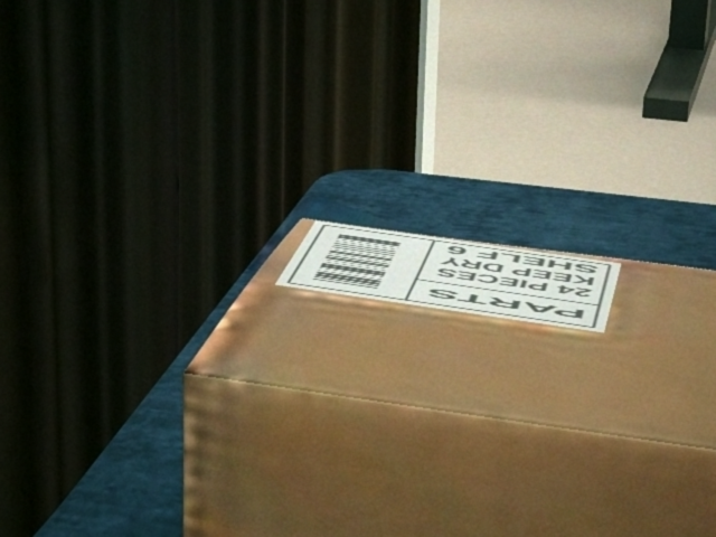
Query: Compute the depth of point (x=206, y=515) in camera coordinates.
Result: 419 mm
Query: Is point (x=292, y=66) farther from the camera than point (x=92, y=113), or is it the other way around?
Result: point (x=292, y=66)
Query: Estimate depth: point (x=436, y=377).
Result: 408 mm
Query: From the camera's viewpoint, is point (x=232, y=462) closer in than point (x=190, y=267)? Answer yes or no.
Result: yes
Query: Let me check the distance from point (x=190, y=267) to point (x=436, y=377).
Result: 368 mm
